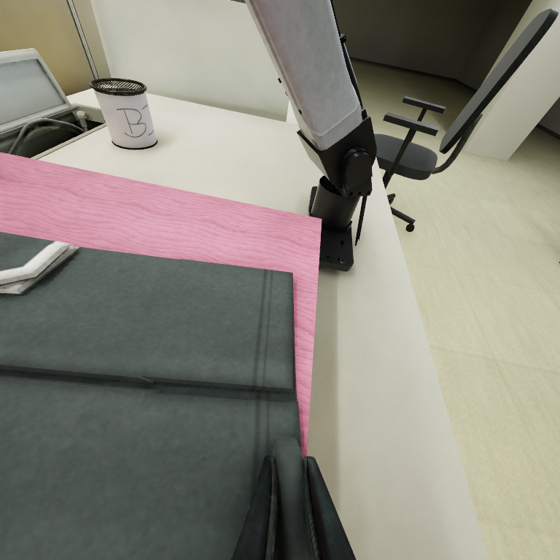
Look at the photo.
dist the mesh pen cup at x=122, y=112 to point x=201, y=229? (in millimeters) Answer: Around 430 millimeters.
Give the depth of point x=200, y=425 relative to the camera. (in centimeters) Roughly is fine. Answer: Around 10 centimeters.
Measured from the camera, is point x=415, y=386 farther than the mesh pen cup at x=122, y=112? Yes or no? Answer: No.
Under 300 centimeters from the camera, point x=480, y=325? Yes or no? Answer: Yes.
